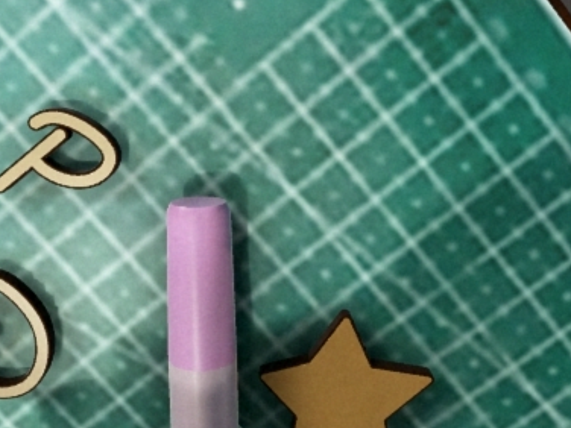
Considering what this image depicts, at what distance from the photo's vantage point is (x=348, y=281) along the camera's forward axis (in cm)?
12.5

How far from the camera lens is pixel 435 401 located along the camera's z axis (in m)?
0.13

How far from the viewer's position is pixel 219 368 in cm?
11.5

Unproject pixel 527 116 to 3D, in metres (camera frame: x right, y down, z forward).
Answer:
(0.040, -0.017, 0.118)

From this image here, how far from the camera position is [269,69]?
0.12 metres

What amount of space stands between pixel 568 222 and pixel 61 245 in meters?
0.09

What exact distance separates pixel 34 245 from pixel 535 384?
0.310ft

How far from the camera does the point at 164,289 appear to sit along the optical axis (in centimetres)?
12.4

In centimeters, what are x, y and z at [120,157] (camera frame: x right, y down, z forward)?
(-2.8, -1.0, 11.6)

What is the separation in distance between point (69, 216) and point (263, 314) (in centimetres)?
3.9

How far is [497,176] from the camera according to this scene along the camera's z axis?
0.12 m

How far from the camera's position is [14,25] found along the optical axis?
11.2cm

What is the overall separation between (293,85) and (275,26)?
0.034 feet

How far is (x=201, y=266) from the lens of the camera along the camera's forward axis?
110mm

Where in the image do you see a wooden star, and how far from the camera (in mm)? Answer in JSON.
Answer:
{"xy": [334, 372], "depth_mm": 125}
